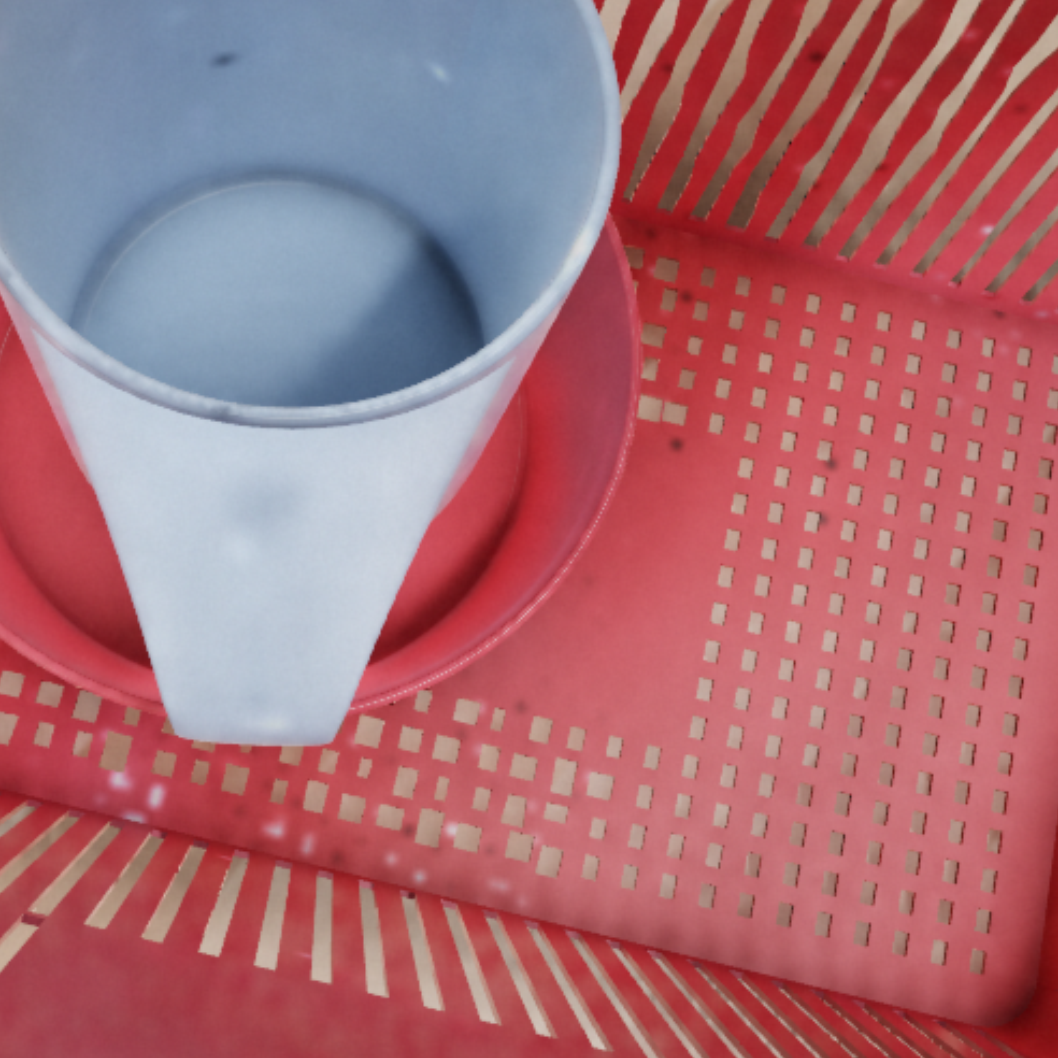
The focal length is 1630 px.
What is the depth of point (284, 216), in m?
0.29
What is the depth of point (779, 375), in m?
0.30
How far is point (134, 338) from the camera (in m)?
0.28
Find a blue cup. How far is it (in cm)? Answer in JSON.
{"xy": [347, 261], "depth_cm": 29.1}
